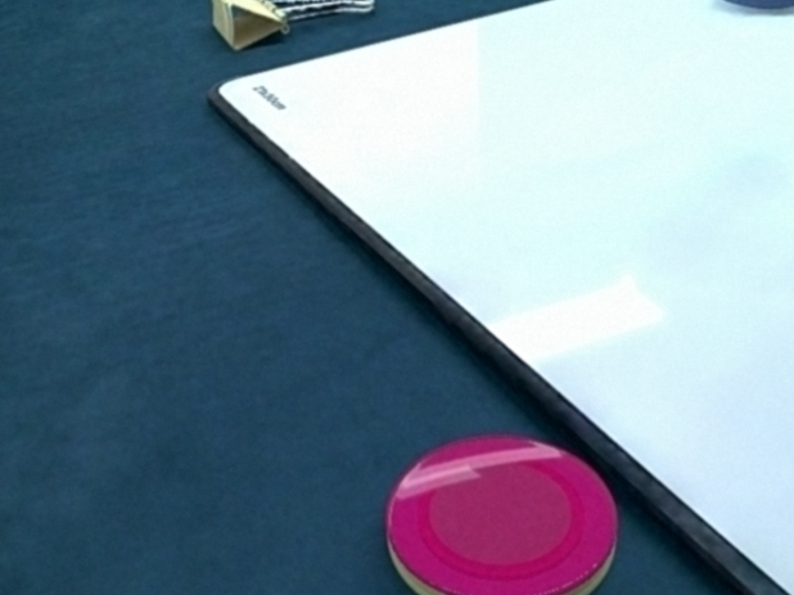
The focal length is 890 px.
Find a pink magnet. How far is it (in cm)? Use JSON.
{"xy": [506, 546], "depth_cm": 11.2}
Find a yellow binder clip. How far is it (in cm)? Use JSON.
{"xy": [266, 21], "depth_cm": 30.9}
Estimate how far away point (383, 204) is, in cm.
19.4
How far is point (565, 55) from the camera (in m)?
0.257
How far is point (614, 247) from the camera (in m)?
0.172
